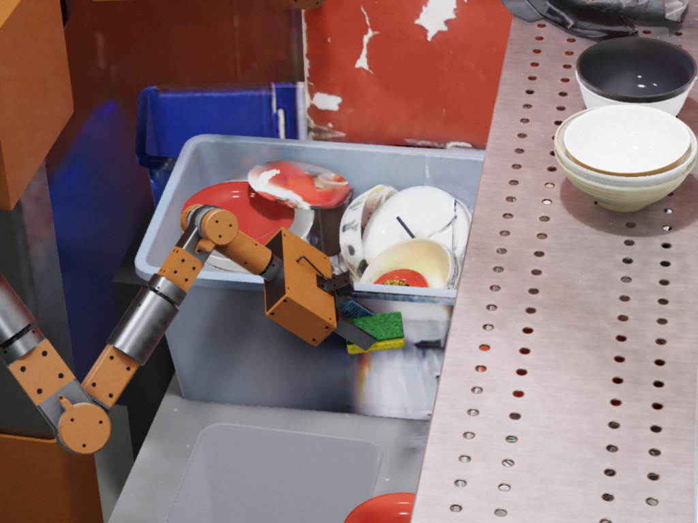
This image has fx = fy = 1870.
At what distance from the camera does the bowl at x=648, y=68 appear, in feet? A rough figure will do. ~8 ft
please estimate depth for the shiny plate at x=284, y=178
In feet, please. A rough figure will do. ~11 ft
Estimate the distance that separates the shiny plate at x=284, y=178 and the spot at pixel x=599, y=127. In feet, please. A rough figure will do. ~3 ft
For this image, determine the depth of the spot at pixel x=327, y=262. In feet, please. A rough figure will do. ~8 ft
